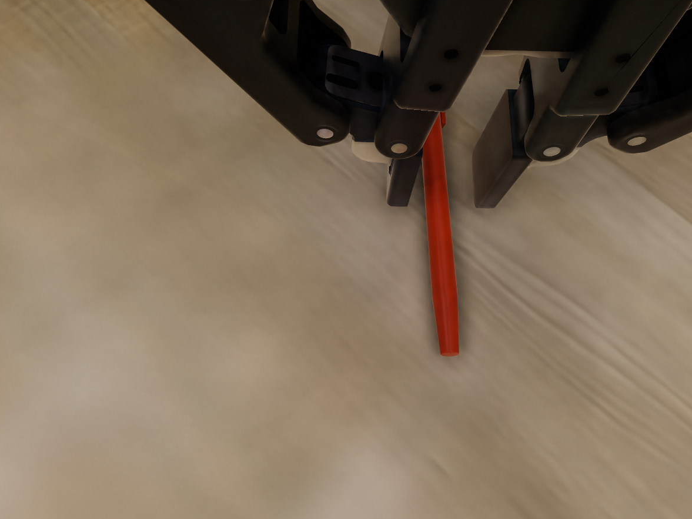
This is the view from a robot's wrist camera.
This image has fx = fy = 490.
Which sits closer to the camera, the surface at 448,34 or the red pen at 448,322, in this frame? surface at 448,34
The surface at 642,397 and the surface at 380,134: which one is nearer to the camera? surface at 380,134
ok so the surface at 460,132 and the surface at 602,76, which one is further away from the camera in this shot surface at 460,132
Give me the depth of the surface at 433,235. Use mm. 162
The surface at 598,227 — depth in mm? 171
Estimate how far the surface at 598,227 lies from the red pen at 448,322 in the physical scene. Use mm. 68
